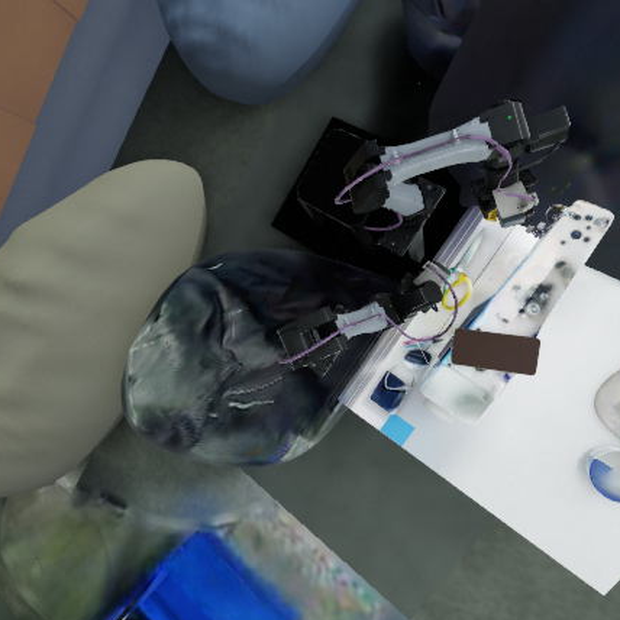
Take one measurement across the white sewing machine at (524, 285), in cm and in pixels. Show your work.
Real span ~ 49.9 cm
Endpoints: (440, 405), (585, 201)
Apparent span = sqrt((585 - 440)**2 + (405 - 201)**2) = 250 px
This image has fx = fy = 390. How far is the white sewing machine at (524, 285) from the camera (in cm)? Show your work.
Distance = focal length * real span / apparent span = 390 * 49.9 / 250 = 77.8 cm
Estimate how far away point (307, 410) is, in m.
1.42
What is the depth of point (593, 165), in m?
0.93
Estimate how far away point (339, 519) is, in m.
1.93
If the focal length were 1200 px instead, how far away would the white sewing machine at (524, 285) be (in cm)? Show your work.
Distance = focal length * real span / apparent span = 1200 * 49.9 / 250 = 239.5 cm
